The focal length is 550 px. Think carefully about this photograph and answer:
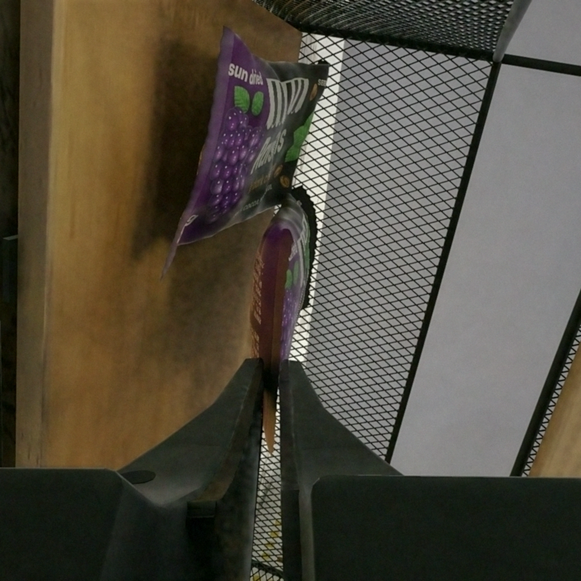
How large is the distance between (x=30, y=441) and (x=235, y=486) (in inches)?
3.01

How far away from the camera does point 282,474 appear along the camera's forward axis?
0.254 ft

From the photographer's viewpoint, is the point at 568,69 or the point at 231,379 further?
the point at 568,69

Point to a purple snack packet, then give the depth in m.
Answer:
(291,240), 0.128 m

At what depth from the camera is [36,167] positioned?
0.109 metres

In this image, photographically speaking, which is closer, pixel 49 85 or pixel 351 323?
pixel 49 85

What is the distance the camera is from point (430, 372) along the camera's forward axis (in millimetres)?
508

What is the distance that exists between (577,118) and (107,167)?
12.76 inches

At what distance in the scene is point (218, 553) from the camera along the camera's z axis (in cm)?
6.3

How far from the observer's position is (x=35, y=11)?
100 millimetres

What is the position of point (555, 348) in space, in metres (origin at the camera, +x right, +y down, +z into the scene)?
(0.216, 0.047, 0.446)

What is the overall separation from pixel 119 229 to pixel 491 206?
32.6cm

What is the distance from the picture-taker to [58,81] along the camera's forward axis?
104mm

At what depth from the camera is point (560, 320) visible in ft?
1.413

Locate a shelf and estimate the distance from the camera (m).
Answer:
[91, 337], 0.138 m

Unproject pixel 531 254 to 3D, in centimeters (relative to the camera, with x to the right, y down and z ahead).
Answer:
(18.0, -2.7, 40.8)

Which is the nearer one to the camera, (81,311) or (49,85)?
(49,85)

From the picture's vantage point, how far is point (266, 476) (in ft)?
1.006

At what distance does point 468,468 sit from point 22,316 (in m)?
0.535
